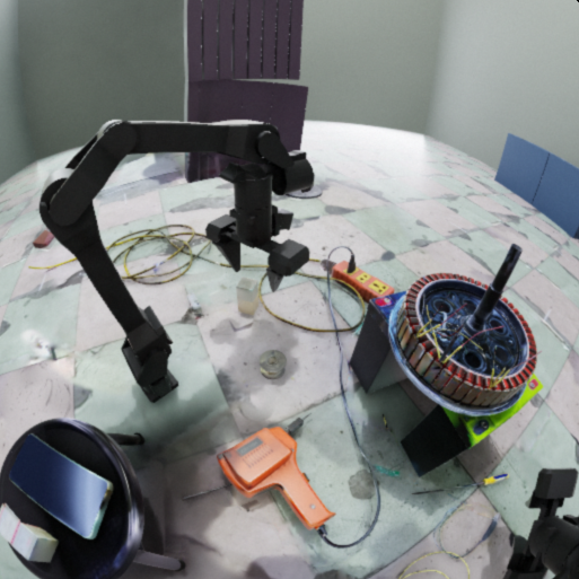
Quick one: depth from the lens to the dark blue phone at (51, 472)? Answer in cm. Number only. 21.3
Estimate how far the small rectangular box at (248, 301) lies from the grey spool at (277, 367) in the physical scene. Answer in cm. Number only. 16.7
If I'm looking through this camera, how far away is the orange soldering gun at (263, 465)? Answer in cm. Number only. 32.5
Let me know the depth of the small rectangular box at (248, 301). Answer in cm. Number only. 60.0
